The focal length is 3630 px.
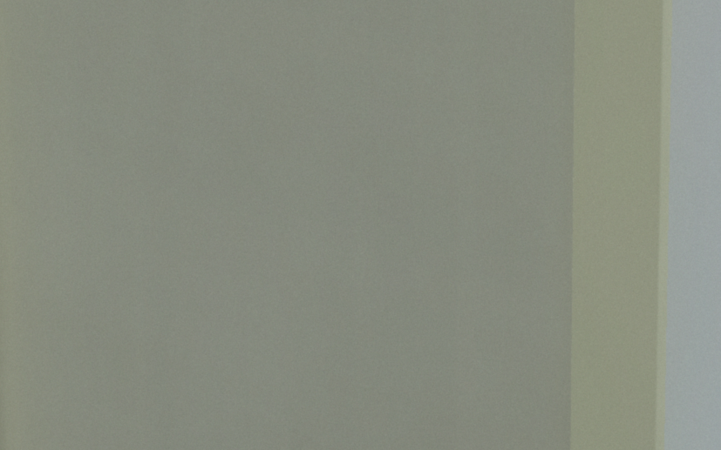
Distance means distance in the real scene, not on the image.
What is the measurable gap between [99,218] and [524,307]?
57.6cm

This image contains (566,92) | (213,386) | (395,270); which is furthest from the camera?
(213,386)

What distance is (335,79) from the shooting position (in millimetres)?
3344

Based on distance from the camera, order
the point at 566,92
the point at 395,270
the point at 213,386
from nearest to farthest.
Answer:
the point at 566,92
the point at 395,270
the point at 213,386

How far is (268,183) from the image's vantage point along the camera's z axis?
11.286ft

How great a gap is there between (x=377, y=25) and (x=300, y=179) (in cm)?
19.7

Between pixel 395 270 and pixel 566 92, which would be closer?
pixel 566 92

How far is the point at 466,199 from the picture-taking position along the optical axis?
3255 millimetres

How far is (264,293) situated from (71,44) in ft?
1.108

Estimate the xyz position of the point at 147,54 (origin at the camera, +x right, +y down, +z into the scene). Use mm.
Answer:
(-207, -166, 3525)

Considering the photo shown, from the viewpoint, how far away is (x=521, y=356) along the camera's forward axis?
3249 mm

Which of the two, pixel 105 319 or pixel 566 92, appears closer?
pixel 566 92

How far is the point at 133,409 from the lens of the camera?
3.660m

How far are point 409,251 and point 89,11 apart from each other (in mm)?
463

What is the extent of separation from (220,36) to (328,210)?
20.2cm

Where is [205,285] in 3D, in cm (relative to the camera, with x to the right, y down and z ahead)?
(-15.1, 6.0, 353.9)

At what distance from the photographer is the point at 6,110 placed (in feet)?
12.144

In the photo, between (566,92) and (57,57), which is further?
(57,57)

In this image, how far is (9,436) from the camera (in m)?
3.819

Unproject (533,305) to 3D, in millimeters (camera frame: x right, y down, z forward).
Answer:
(154, 72, 3224)

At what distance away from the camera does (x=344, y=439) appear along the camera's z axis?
344.3 cm

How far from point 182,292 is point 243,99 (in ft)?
0.764

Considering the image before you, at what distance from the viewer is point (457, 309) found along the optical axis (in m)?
3.295
